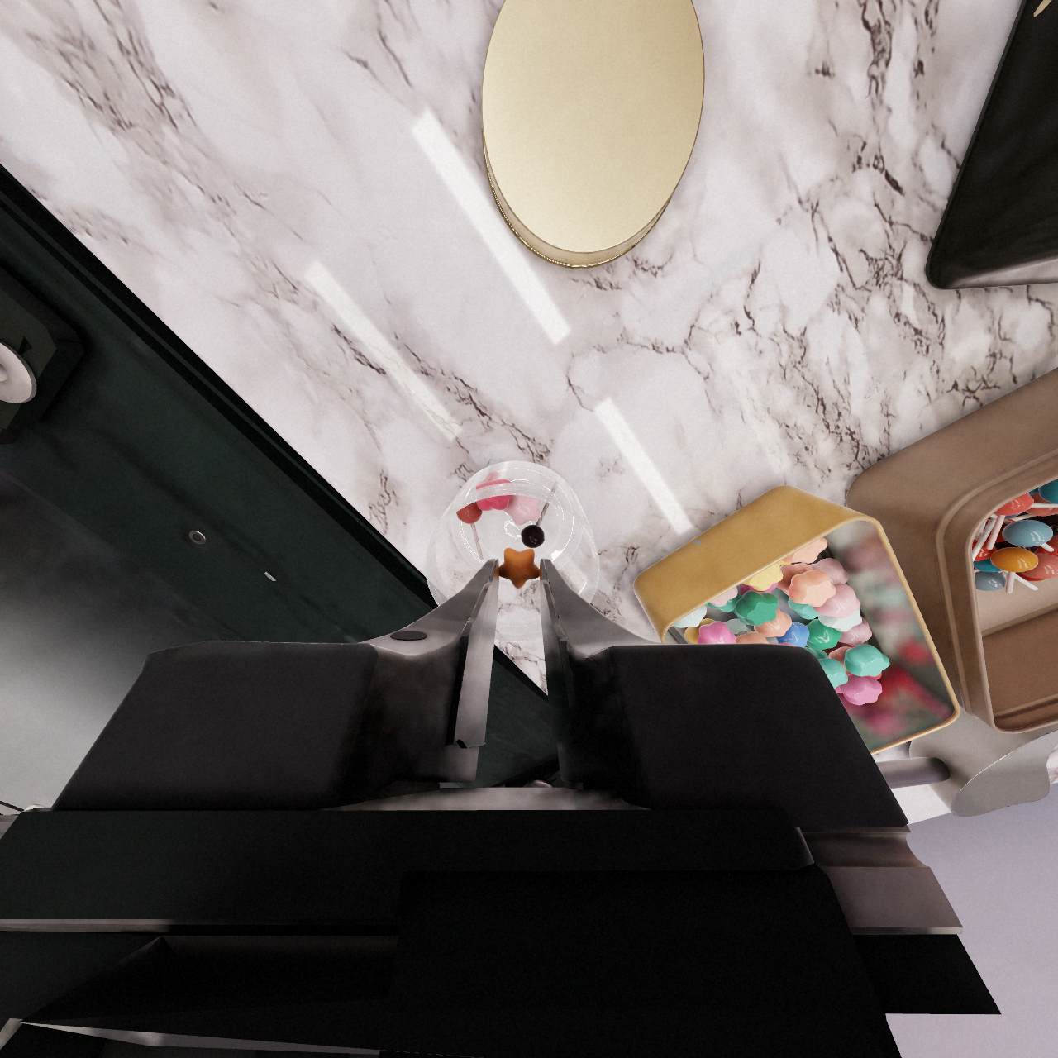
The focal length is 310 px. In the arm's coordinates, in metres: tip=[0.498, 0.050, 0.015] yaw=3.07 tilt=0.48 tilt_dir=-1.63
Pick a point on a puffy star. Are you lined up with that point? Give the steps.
Puffy star: pixel (822, 589)
Where the gripper would land: (520, 516)
Gap right in the image ≈ 0.176 m
Gap up in the image ≈ -0.040 m
Image right, in the arm's axes = (cos(yaw), sin(yaw)) = (cos(3.07), sin(3.07)) = (-0.997, 0.072)
Image up, in the arm's axes = (-sin(yaw), cos(yaw)) = (-0.072, -0.997)
Move = gap right × image right + gap up × image up = 0.176 × (-0.997, 0.072) + (-0.040) × (-0.072, -0.997) = (-0.173, 0.053) m
Goal = tip + move = (0.498, 0.050) + (-0.173, 0.053) = (0.325, 0.103) m
Distance to move = √((-0.173)² + 0.053²) = 0.181 m
Lined up (within 0.02 m)? 0.181 ≥ 0.02, so no
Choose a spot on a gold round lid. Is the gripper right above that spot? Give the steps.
Gold round lid: pixel (598, 98)
Where the gripper would land: (520, 516)
Gap right in the image ≈ 0.030 m
Gap up in the image ≈ 0.163 m
Image right, in the arm's axes = (cos(yaw), sin(yaw)) = (cos(3.07), sin(3.07)) = (-0.997, 0.072)
Image up, in the arm's axes = (-sin(yaw), cos(yaw)) = (-0.072, -0.997)
Move = gap right × image right + gap up × image up = 0.030 × (-0.997, 0.072) + 0.163 × (-0.072, -0.997) = (-0.042, -0.160) m
Goal = tip + move = (0.498, 0.050) + (-0.042, -0.160) = (0.456, -0.110) m
Distance to move = √((-0.042)² + (-0.160)²) = 0.165 m
Lined up (within 0.02 m)? 0.165 ≥ 0.02, so no
